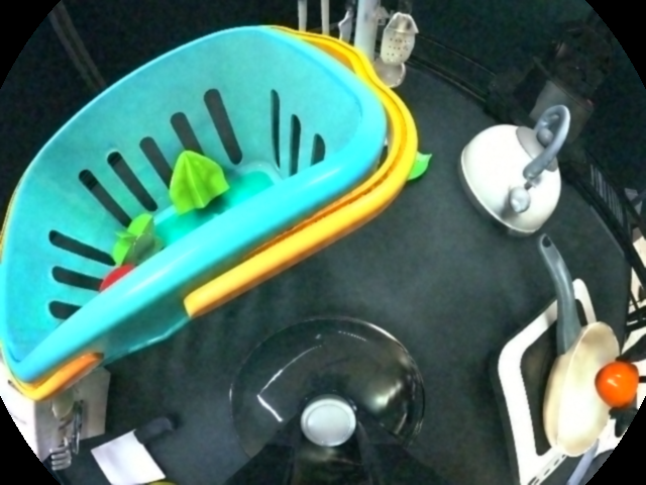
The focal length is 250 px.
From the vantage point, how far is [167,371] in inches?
6.16

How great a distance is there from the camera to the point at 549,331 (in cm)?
13.3

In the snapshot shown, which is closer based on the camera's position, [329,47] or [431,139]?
[329,47]

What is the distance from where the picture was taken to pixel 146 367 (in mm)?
156

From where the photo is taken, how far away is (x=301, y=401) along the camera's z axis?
0.11m

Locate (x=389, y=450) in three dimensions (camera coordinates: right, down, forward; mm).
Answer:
(25, 79, 68)

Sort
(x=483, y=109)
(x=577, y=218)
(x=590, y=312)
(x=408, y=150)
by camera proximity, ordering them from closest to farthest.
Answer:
(x=408, y=150) < (x=590, y=312) < (x=577, y=218) < (x=483, y=109)

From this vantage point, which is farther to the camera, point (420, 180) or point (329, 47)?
point (420, 180)

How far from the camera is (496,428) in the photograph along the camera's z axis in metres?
0.13

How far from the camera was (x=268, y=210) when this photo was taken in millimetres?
60

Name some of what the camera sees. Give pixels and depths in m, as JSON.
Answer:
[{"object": "cream frying pan", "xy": [573, 364], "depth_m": 0.116}, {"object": "toy cleaver", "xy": [167, 420], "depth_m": 0.129}, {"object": "cream kettle", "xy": [481, 170], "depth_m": 0.192}, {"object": "teal bin", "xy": [318, 209], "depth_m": 0.069}, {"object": "kitchen utensil", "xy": [346, 24], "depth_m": 0.140}, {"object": "perforated toy utensil", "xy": [407, 29], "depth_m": 0.147}]

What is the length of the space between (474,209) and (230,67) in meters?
0.26

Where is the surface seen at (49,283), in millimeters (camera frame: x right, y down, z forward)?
(-193, 29, 94)

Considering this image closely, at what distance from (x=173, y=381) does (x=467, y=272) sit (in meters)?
0.27

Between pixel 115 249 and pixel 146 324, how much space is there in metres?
0.16

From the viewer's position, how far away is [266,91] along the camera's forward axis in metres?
0.16

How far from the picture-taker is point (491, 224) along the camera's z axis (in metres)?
0.21

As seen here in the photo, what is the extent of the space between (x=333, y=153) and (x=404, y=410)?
143 millimetres
